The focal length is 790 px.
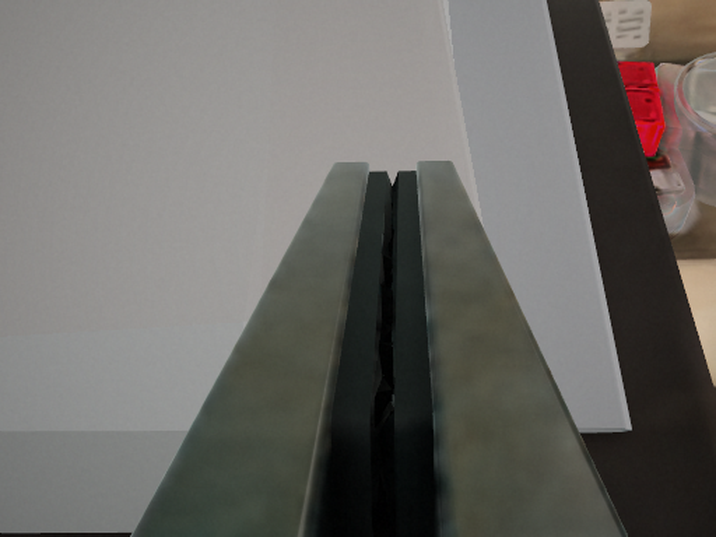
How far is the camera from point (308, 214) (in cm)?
7.0

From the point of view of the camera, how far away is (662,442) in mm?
113

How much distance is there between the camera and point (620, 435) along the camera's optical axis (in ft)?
0.374

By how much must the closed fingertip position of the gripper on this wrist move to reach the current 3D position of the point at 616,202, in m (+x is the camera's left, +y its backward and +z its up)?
(-0.042, -0.051, 0.011)

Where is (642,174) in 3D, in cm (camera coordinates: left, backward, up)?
(-5.2, -14.6, 1.7)

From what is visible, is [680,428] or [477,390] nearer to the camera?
[477,390]

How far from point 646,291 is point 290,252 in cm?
8.6

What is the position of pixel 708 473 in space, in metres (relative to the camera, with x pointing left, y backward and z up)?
(-0.048, -0.110, -0.028)

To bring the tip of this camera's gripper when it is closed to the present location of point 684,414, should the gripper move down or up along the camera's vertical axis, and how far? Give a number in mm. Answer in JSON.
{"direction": "down", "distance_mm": 22}

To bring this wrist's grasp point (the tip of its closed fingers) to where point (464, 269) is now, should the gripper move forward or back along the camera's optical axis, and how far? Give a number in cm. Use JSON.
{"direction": "back", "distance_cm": 3.5}

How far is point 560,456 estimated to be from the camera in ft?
0.116

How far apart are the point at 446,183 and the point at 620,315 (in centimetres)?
6.1

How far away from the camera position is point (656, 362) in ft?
0.397

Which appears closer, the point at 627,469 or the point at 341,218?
the point at 341,218

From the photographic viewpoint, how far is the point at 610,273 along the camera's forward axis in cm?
13.2

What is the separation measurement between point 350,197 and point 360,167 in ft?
0.039

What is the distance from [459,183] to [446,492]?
0.160ft

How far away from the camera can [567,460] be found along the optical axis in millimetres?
35

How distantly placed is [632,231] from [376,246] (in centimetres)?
8.7

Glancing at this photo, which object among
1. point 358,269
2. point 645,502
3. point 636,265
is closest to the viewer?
point 358,269

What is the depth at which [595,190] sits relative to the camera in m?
0.144

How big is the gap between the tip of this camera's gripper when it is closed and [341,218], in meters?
0.024

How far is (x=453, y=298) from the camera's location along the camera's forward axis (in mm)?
52

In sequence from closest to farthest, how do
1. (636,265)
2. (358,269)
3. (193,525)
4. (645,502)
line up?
(193,525) < (358,269) < (645,502) < (636,265)

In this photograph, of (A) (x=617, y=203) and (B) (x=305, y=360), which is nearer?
(B) (x=305, y=360)

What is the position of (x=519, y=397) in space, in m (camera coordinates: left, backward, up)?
(-0.008, -0.040, -0.007)

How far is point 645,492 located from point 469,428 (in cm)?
8.2
